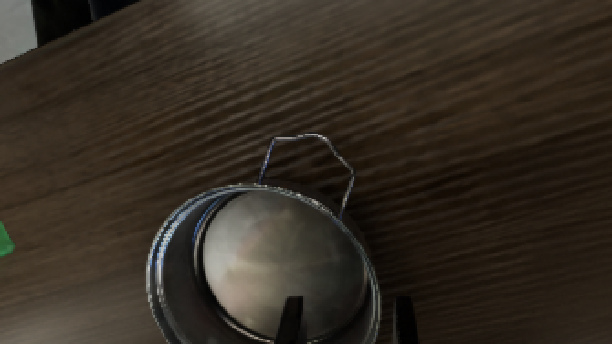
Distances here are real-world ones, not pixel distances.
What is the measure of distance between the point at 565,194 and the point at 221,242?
153mm

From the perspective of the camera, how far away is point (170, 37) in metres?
0.23

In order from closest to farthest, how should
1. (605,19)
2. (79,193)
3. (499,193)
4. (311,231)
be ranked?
1. (605,19)
2. (499,193)
3. (311,231)
4. (79,193)

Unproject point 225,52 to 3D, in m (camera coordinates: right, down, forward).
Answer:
(-0.032, -0.049, 0.222)

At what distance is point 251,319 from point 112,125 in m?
0.11

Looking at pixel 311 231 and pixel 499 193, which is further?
pixel 311 231

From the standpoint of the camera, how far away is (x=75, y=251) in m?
0.27

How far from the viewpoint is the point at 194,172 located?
24.1 cm

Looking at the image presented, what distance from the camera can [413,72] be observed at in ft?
0.67

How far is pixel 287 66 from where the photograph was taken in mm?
217

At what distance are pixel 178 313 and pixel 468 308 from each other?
0.13 metres

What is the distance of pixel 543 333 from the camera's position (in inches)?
8.66

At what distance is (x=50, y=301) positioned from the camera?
0.28 m

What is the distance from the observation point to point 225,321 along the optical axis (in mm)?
255

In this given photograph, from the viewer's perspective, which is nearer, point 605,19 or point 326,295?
point 605,19

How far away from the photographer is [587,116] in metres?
0.19

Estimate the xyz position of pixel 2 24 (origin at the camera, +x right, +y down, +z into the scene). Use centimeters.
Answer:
(-55.6, -27.0, 104.9)

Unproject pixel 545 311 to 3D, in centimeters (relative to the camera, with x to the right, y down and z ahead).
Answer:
(10.6, 6.2, 21.7)

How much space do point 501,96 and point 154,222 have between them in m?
0.17

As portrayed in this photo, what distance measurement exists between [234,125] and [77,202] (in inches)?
3.54

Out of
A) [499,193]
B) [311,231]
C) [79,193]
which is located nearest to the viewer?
[499,193]

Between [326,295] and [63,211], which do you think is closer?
[326,295]

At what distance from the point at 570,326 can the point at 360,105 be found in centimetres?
13.5
